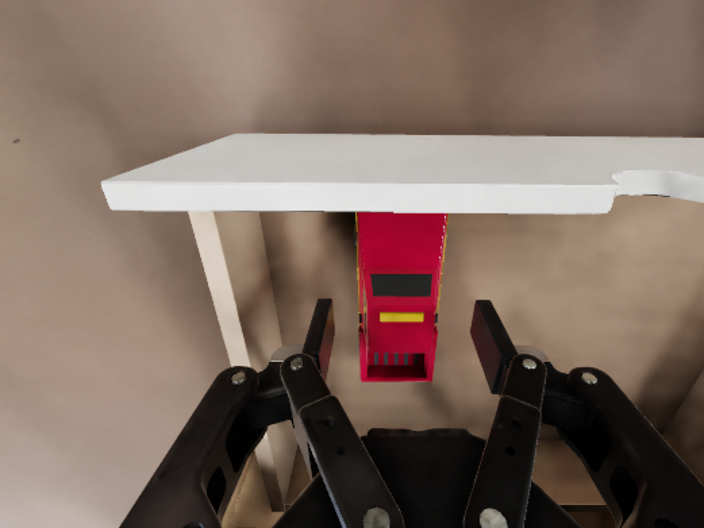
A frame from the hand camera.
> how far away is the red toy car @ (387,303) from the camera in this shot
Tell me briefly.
The camera is 158 mm from the red toy car @ (387,303).
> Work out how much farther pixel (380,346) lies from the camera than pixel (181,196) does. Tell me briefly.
My estimate is 75 mm.
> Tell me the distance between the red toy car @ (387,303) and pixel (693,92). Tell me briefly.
I get 198 mm.
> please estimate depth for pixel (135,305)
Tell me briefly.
260 mm.
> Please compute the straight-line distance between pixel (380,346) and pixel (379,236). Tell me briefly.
approx 56 mm
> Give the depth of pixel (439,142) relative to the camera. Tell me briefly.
Estimated at 150 mm.
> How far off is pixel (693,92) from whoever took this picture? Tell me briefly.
Its depth is about 162 mm.
